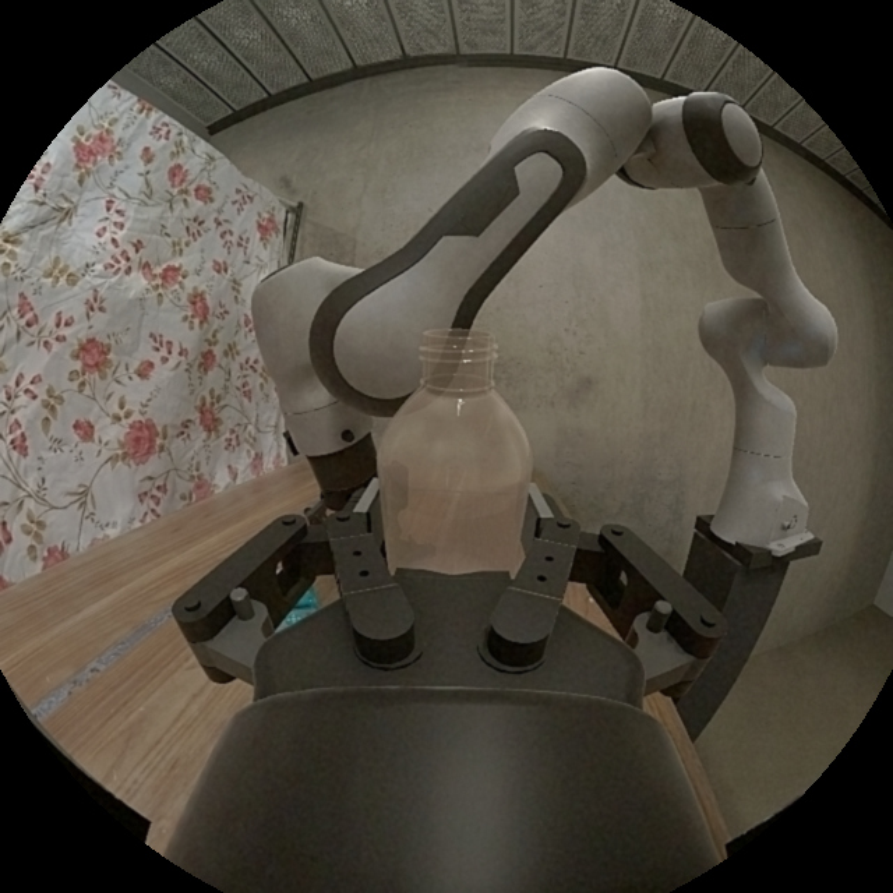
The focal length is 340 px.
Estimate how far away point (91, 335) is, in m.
0.315
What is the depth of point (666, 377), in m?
0.856
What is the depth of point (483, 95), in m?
0.762
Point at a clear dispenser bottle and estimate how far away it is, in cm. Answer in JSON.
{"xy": [456, 416], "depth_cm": 10.7}
